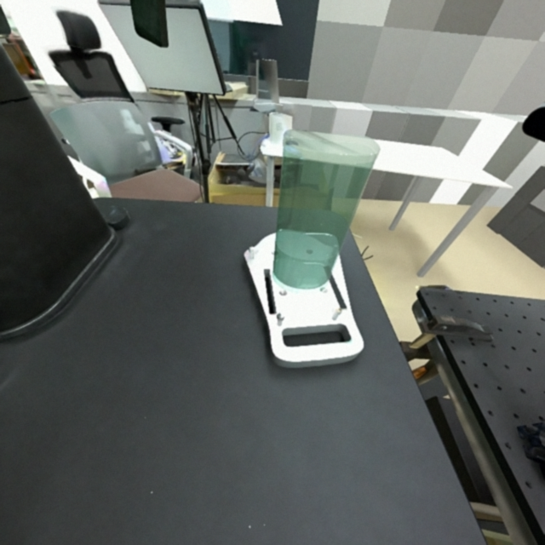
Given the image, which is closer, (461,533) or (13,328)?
(461,533)

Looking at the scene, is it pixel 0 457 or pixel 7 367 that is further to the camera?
pixel 7 367

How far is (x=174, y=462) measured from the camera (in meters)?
0.21

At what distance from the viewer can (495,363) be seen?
0.960 feet

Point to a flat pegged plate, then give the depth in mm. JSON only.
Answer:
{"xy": [324, 317], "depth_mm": 314}

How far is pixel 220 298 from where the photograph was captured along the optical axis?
354mm

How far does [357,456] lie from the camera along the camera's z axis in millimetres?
223

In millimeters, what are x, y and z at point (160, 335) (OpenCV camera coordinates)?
(-162, 91, 303)

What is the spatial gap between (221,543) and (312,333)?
0.733ft

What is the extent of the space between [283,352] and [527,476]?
271 mm

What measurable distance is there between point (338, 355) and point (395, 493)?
0.13m

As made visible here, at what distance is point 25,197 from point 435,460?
57.6 centimetres

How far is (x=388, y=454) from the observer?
0.739ft

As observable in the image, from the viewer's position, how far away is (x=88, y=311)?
0.32 m

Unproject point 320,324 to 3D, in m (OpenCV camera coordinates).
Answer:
(0.070, 0.076, 0.304)

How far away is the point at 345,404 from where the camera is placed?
256mm

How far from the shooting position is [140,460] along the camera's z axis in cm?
21.1

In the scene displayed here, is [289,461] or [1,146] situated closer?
[289,461]
